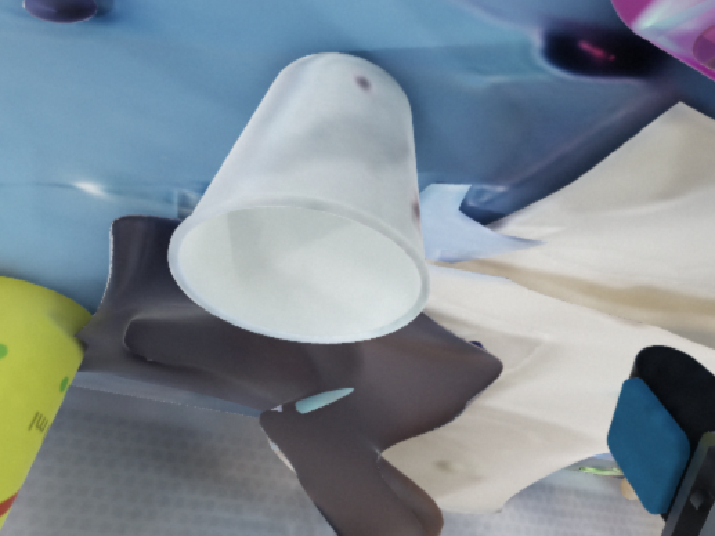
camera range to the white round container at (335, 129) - 13.8 centimeters.
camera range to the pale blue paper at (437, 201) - 22.0 centimeters.
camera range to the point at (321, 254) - 18.9 centimeters.
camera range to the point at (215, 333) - 34.9 centimeters.
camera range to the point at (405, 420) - 33.1 centimeters.
